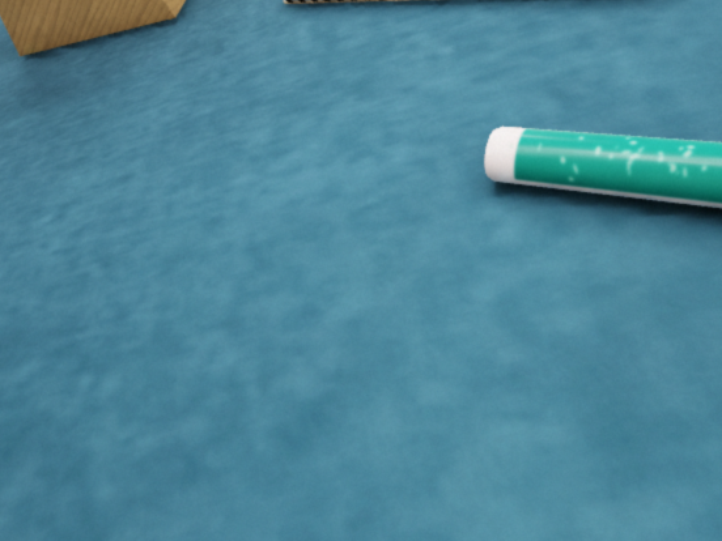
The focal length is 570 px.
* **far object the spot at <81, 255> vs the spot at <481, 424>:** The spot at <81, 255>.
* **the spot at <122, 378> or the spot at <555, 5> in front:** The spot at <122, 378>.
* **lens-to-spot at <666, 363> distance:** 0.130 metres.
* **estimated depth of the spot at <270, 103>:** 0.271 metres.
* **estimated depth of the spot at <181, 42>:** 0.354 metres.
